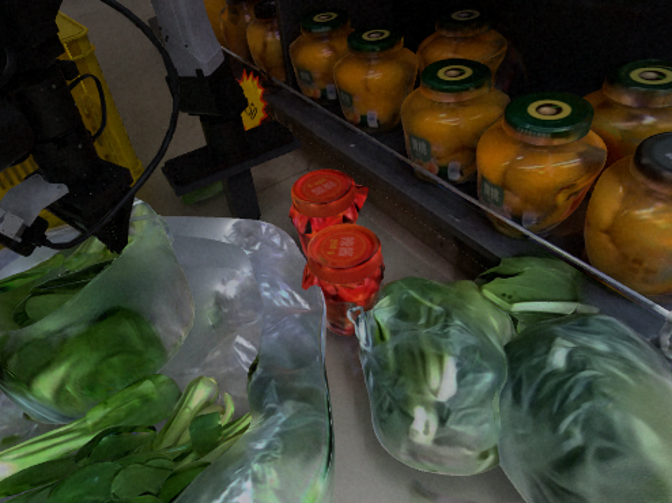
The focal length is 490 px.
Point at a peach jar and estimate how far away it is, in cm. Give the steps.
Pixel: (528, 186)
Opposite edges: (493, 125), (590, 187)
Size in pixels = √((590 − 493)² + (187 − 125)²) = 115 px
Real size ≈ 12.6 cm
Distance from the camera = focal length × real size / size in pixels = 490 × 12.6 / 115 = 53.7 cm
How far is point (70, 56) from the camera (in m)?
0.808
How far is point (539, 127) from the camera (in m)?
0.498
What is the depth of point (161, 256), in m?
0.592
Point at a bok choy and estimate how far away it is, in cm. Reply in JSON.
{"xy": [93, 252], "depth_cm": 54.7}
